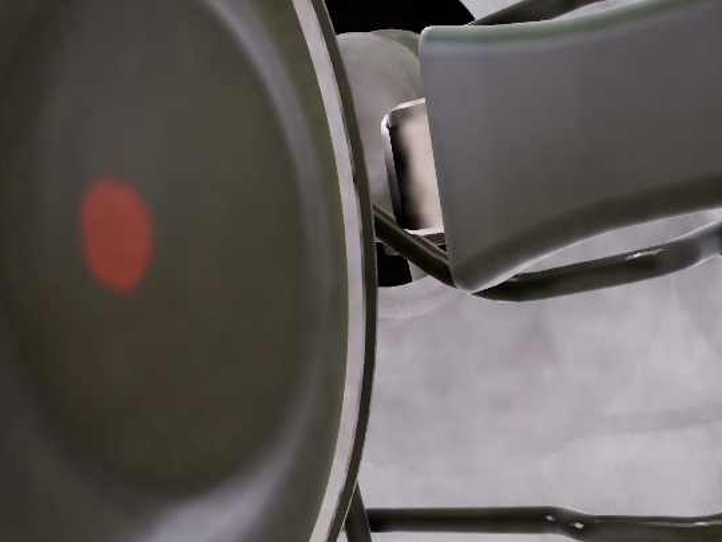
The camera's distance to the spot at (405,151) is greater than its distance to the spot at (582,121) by 50 mm.
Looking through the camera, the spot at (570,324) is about 237 mm away.
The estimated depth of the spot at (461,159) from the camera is 139 mm.
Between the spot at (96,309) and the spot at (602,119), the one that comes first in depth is the spot at (602,119).
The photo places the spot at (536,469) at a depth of 250 mm.
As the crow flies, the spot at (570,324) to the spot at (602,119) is 139 mm.
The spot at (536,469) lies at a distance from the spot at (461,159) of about 141 mm.
